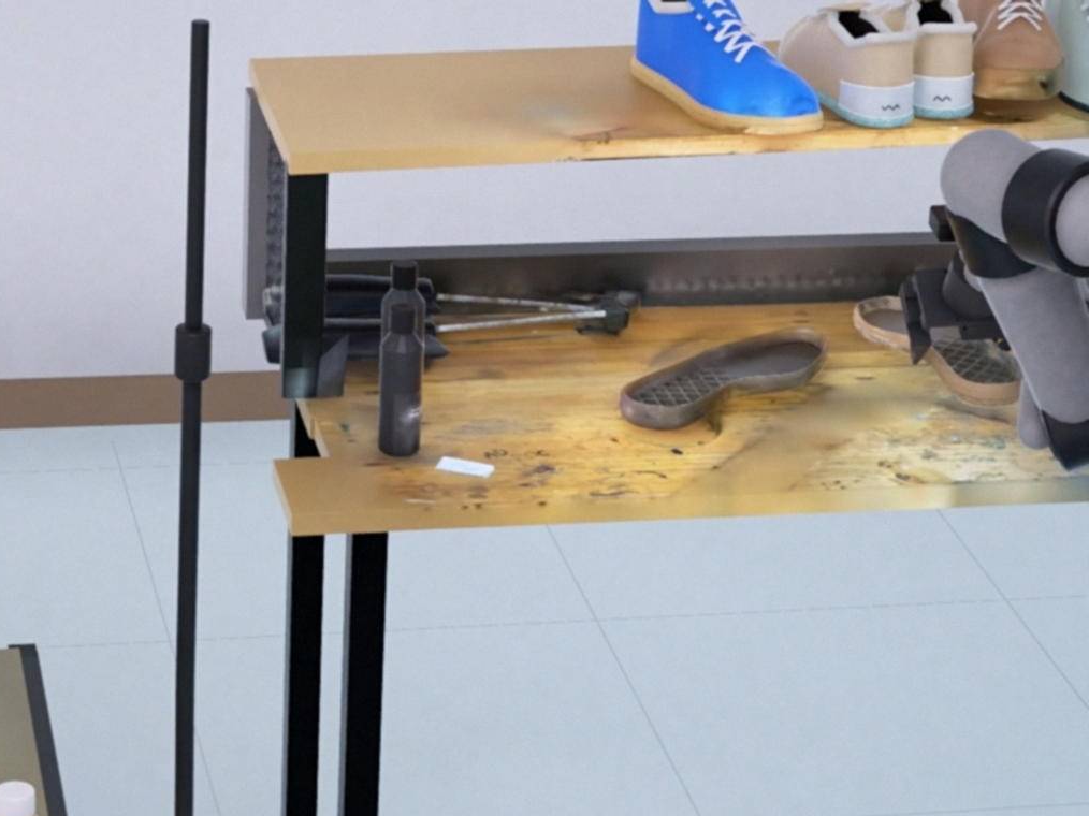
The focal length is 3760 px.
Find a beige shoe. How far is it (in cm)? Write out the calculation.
Location: (829, 59)
Edges: (829, 107), (882, 22)
Apparent size = sqrt((882 - 829)^2 + (107 - 22)^2) = 100 px
Physical size: about 9.7 cm
Distance from the camera = focal length * physical size / apparent size = 3760 * 9.7 / 100 = 364.7 cm
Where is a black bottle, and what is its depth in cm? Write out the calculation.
Location: (392, 393)
Edges: (398, 457), (402, 334)
Apparent size = sqrt((402 - 398)^2 + (457 - 334)^2) = 123 px
Physical size: about 12.0 cm
Distance from the camera = focal length * physical size / apparent size = 3760 * 12.0 / 123 = 366.8 cm
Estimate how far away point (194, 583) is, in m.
3.282
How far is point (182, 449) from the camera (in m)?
3.231
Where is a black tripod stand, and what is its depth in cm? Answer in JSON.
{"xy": [192, 362], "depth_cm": 318.6}
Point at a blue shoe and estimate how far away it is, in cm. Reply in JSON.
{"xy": [707, 72], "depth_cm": 363.0}
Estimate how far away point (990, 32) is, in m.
3.695
